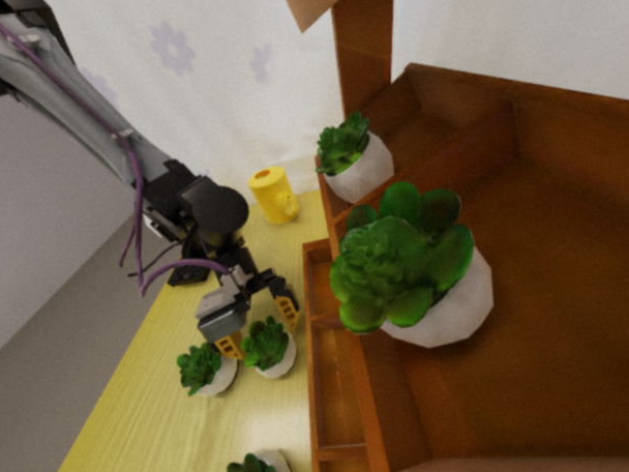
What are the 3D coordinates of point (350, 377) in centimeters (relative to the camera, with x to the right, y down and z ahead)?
(4.3, 17.9, 25.2)

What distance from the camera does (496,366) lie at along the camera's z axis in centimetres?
8.7

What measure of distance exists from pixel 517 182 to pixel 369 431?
0.14 m

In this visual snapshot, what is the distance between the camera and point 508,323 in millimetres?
91

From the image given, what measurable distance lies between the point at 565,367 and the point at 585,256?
0.151 ft

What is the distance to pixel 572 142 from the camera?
8.5cm

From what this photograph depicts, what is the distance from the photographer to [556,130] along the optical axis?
0.291ft

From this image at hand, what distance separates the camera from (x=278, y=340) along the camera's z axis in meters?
0.25

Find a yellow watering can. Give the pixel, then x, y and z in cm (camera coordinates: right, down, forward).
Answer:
(274,192), at (-9.5, -10.1, 44.0)

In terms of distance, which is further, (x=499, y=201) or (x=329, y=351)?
(x=329, y=351)

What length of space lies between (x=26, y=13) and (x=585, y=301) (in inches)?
18.69

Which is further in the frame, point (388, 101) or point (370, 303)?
point (388, 101)

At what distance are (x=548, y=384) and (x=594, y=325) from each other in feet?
0.09

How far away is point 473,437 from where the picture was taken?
0.268 ft

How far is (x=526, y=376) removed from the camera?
3.17 inches

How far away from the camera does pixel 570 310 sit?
8.1cm

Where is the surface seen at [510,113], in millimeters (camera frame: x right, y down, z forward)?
(99, -63, 102)

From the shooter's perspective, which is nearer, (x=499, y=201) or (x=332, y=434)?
(x=499, y=201)

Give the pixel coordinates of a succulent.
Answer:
(349, 174)
